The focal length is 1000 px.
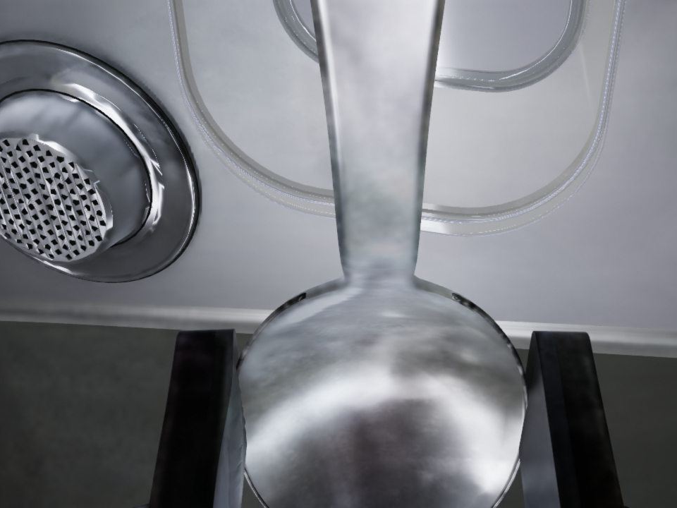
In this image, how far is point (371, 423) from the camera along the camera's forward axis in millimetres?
142

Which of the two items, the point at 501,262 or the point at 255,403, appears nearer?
the point at 255,403

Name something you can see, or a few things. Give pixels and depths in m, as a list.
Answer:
- sink strainer [7, 107]: 0.393 m

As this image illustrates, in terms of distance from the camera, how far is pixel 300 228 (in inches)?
15.70

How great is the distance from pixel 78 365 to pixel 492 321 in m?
0.347

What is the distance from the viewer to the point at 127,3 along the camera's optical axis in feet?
1.188

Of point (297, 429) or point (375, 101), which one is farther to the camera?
point (297, 429)

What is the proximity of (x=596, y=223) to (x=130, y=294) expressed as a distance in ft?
0.680

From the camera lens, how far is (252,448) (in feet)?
0.458

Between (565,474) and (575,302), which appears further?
(575,302)

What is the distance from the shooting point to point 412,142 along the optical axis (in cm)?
7.7

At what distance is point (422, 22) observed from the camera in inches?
2.62

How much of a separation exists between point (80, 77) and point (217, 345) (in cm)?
28.3

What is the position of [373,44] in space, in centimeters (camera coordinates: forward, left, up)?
(6.8, -0.2, 1.4)

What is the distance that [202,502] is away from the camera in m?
0.107

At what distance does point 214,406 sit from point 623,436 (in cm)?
26.2

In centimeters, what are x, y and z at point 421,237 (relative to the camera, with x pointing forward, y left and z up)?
(38.5, -3.2, 0.6)

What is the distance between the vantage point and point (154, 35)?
0.367 meters
